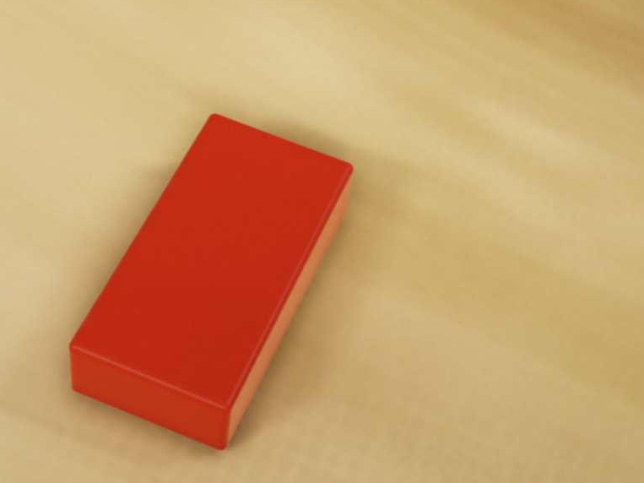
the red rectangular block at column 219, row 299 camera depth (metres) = 0.261
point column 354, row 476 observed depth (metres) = 0.260
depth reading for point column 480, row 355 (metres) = 0.278
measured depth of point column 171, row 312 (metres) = 0.258
